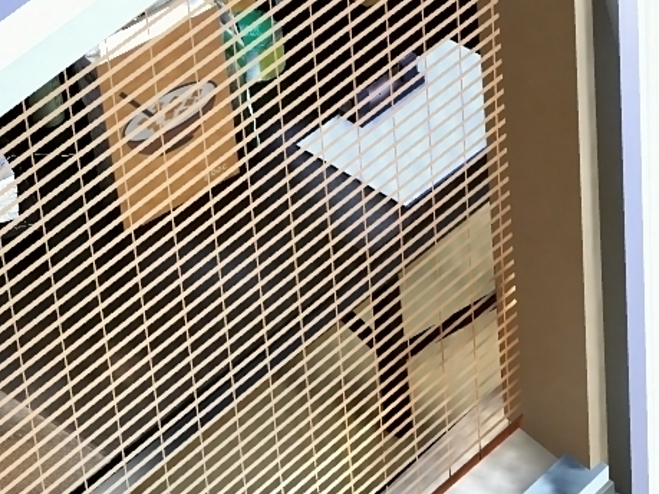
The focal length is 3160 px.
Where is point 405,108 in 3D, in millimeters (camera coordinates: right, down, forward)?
(105, -191, 4371)

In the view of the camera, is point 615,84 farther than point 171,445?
No

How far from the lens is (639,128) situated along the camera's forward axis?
316.4 centimetres

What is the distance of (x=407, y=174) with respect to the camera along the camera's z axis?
4265 millimetres

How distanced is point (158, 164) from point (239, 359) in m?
0.326

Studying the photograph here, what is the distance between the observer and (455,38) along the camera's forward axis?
497.1 cm

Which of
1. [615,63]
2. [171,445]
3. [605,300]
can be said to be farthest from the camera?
[171,445]

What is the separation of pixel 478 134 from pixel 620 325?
3.374ft

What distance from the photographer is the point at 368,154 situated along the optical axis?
4.303 m

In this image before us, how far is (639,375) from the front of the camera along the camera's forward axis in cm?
338.0

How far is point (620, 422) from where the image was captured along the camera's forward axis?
11.218ft

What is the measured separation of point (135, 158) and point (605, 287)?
1.036m

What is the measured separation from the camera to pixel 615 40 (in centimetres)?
306.8

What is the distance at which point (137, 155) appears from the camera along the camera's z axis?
4.168 meters

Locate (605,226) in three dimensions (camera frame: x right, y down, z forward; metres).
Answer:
(0.283, -0.021, 3.243)

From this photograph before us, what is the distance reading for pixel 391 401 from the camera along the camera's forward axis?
4896 millimetres

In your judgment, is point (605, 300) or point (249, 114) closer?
point (605, 300)

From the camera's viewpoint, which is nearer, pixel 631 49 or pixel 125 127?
pixel 631 49

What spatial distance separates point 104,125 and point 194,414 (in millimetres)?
396

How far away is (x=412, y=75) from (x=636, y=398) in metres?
1.100

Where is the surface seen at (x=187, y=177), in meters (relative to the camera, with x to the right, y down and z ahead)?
(-0.191, -0.094, 4.249)

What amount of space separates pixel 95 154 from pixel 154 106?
0.107m

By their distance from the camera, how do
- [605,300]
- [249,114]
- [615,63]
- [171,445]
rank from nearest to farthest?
[615,63], [605,300], [171,445], [249,114]
